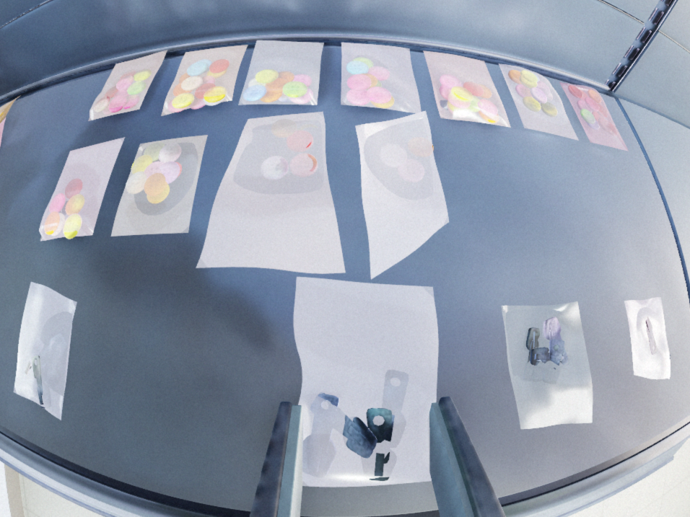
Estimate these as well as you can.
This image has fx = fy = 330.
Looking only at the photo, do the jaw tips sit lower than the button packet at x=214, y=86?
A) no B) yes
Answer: B) yes
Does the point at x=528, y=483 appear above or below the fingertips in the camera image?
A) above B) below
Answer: B) below
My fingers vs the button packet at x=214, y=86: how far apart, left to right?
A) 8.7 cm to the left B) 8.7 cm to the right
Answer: A) 8.7 cm to the left
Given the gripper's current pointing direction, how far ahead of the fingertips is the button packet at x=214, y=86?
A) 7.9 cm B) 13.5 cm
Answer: B) 13.5 cm
